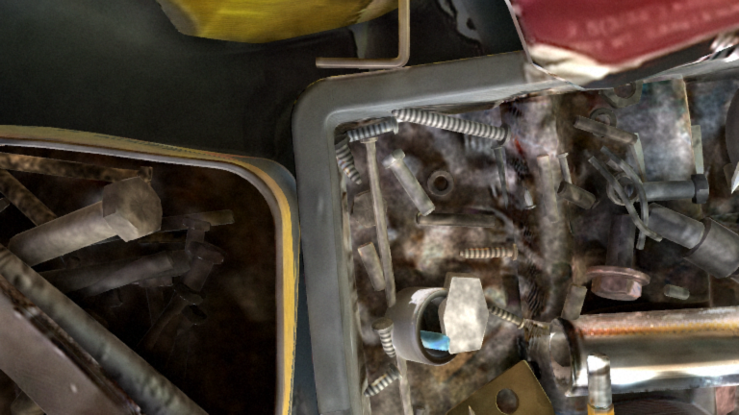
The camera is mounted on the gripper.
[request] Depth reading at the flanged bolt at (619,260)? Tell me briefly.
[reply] The depth of the flanged bolt at (619,260) is 25.6 cm.
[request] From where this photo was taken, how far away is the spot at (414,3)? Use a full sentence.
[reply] The spot at (414,3) appears at a camera distance of 26.7 cm.
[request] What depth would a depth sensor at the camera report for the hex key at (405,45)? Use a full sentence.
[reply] Seen from the camera, the hex key at (405,45) lies at a depth of 22.5 cm.
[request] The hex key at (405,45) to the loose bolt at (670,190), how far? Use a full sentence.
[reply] The estimated distance from the loose bolt at (670,190) to the hex key at (405,45) is 10.9 cm.
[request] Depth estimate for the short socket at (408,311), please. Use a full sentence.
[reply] In camera coordinates, the short socket at (408,311) has a depth of 24.9 cm.
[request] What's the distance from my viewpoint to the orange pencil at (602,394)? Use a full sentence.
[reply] The distance between the lens and the orange pencil at (602,394) is 22.9 cm.
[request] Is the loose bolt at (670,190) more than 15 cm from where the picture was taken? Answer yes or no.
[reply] Yes
